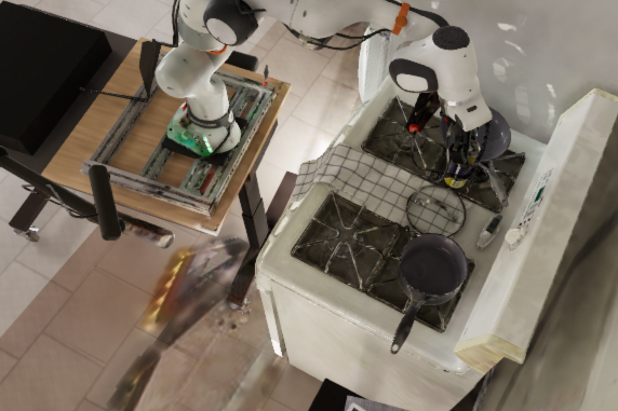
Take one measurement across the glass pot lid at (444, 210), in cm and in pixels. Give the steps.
Real size ≈ 16.7 cm
Opposite edges: (406, 206), (466, 213)
Size in pixels = √((466 - 406)² + (213 - 206)²) = 60 px
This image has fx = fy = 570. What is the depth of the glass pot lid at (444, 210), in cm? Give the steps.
Distance from the camera = focal length · real size / size in pixels = 570 · 16.7 / 60 = 158.7 cm
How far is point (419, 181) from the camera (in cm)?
160.2
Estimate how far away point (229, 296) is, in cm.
223.0
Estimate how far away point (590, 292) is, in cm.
140.7
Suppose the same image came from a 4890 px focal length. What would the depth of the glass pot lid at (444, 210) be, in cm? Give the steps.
Distance from the camera = focal length · real size / size in pixels = 4890 · 16.7 / 60 = 1361.0 cm
